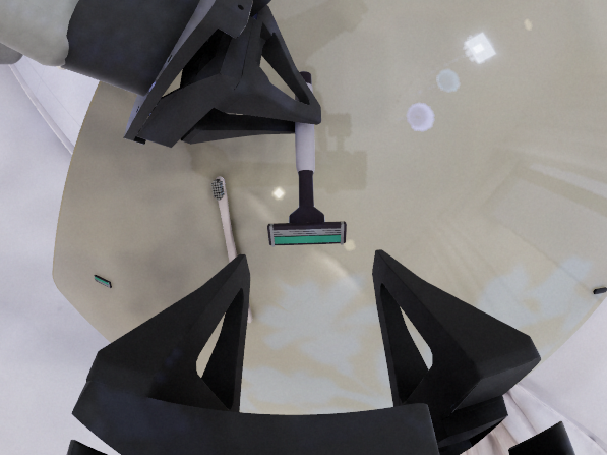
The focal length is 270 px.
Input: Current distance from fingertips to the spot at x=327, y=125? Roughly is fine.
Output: around 6 in
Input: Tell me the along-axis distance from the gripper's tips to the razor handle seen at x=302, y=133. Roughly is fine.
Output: around 3 in
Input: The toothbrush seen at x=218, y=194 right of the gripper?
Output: no
